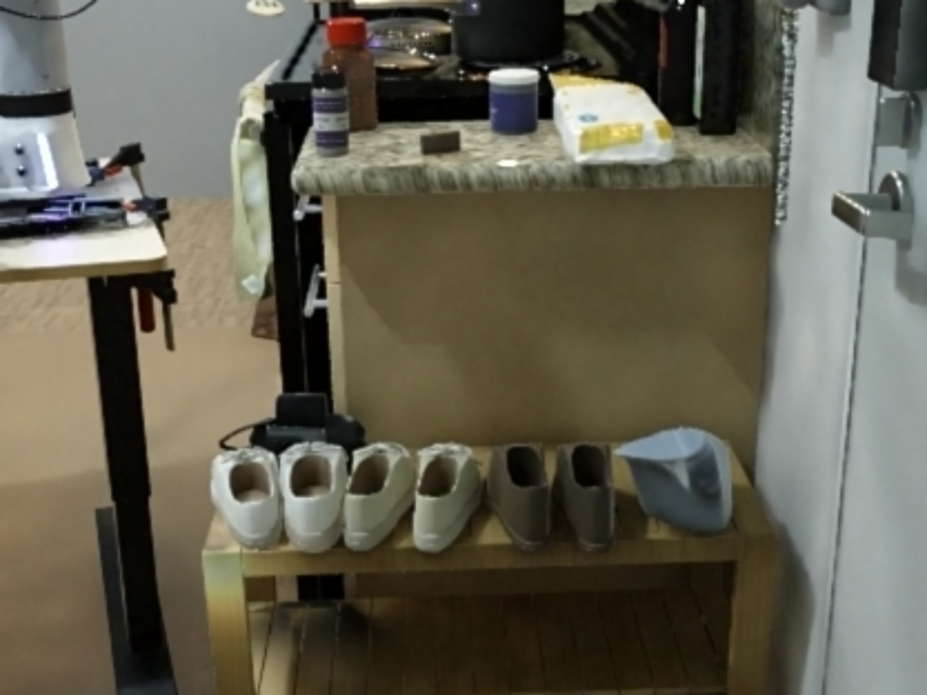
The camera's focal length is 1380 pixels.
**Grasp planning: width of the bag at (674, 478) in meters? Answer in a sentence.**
The true width of the bag at (674, 478) is 0.13 m.

